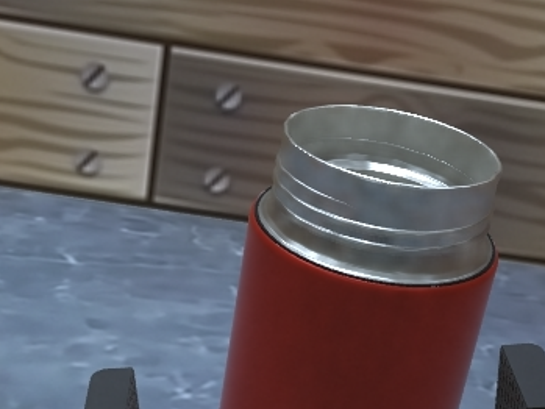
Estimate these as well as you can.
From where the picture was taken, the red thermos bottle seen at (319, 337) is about 23 cm away.
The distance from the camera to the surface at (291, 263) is 22 cm.
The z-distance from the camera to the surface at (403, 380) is 23 cm.
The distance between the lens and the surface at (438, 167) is 26 cm.
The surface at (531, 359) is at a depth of 18 cm.
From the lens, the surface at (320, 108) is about 25 cm away.
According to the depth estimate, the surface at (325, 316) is 22 cm from the camera.
